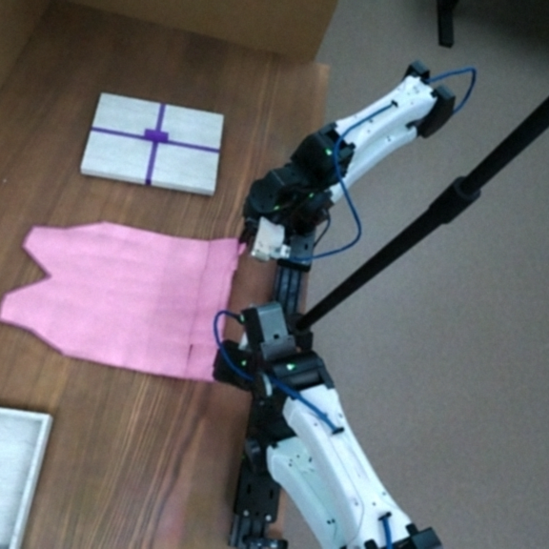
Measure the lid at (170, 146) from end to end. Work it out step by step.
True span ≈ 30.3 cm
Endpoints: (90, 133), (218, 154)
Apparent span = sqrt((218 - 90)^2 + (154 - 133)^2) = 130 px
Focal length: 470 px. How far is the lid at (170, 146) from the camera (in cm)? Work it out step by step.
Depth = focal length * true span / apparent span = 470 * 30.3 / 130 = 109.5 cm
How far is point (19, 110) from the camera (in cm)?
112.5
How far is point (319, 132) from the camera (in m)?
0.773
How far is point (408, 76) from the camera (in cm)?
80.0
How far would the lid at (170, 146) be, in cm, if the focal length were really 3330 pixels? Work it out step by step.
Depth = focal length * true span / apparent span = 3330 * 30.3 / 130 = 776.1 cm
